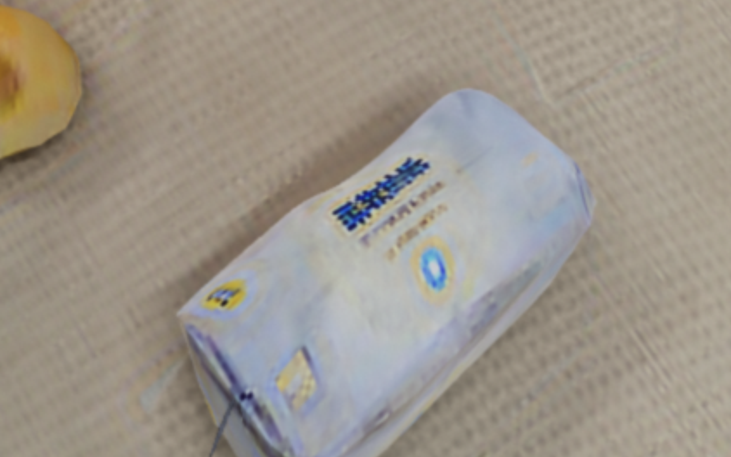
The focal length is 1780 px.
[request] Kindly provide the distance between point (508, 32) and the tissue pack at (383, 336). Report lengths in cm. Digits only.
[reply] 24.8
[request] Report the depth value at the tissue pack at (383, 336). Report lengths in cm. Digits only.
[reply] 88.6
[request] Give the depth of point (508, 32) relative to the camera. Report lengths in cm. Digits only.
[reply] 105.1
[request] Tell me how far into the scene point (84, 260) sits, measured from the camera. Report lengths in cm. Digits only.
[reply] 99.0
